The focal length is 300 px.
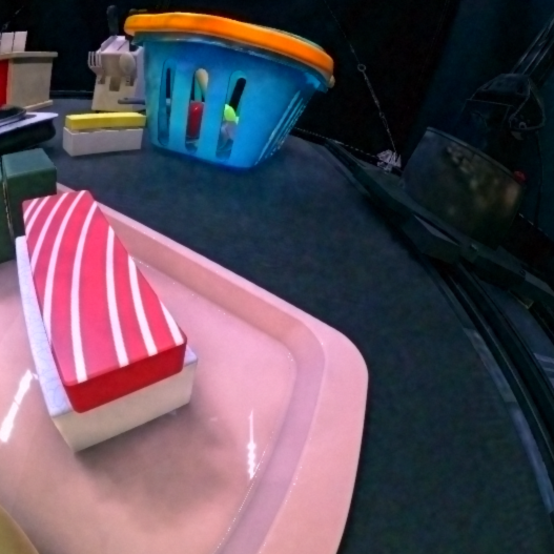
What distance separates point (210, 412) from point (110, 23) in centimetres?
52.8

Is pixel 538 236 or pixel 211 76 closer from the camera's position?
pixel 211 76

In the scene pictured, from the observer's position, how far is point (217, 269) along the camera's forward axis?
115 mm

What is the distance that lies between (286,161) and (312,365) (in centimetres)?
32.6

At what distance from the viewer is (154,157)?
24.6cm

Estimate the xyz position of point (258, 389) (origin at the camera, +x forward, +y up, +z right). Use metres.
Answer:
(0.089, -0.035, -0.006)

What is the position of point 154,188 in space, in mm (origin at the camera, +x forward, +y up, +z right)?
(189, 62, -83)

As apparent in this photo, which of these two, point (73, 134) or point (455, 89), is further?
point (455, 89)

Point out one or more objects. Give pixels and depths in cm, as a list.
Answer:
- blue basket (285, 81): 20.5 cm
- rectangular block (86, 140): 20.5 cm

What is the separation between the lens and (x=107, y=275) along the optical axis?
0.060 metres

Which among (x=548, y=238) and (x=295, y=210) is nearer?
(x=295, y=210)

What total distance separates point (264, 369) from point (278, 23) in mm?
693

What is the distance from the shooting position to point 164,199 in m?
0.180

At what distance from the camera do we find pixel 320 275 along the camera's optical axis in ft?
0.529

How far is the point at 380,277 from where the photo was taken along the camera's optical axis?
185 millimetres

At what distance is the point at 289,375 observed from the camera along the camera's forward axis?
97mm

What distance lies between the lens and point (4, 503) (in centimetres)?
3.4

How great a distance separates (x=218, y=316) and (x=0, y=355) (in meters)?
0.079
